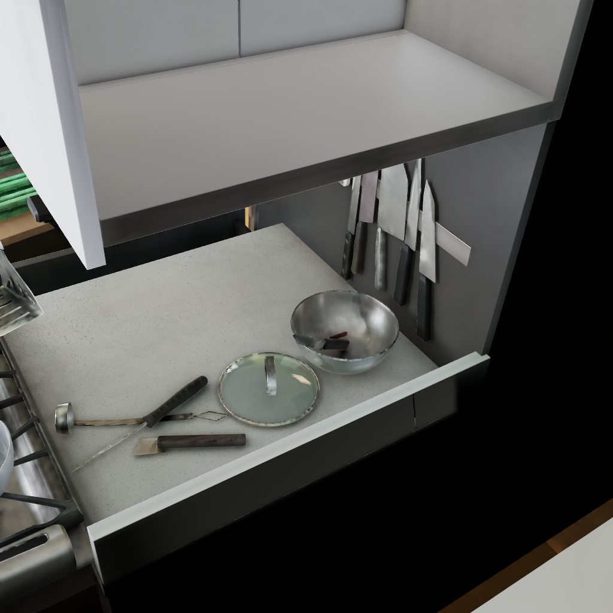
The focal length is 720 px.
**Question:** Compute the norm of the vector from the brown handled utensil seen at (215, 442) to the black handled utensil seen at (156, 415). In millimetres, please.
**Answer:** I get 108 mm.

**Question:** Compute the norm of the vector from the cleaver seen at (392, 218) to the glass pot lid seen at (265, 400). In millimetres, please.
**Answer:** I get 395 mm.

**Question:** Compute the norm of the vector from the slotted turner seen at (8, 272) to point (136, 270). In millimetres, please.
**Answer:** I get 742 mm.

**Question:** Compute the norm of the vector from point (342, 28) to point (487, 179). In millimetres, please.
**Answer:** I get 306 mm.

**Question:** Compute the norm of the vector from point (79, 437) to point (536, 555). In millimetres, please.
**Answer:** I get 1442 mm.

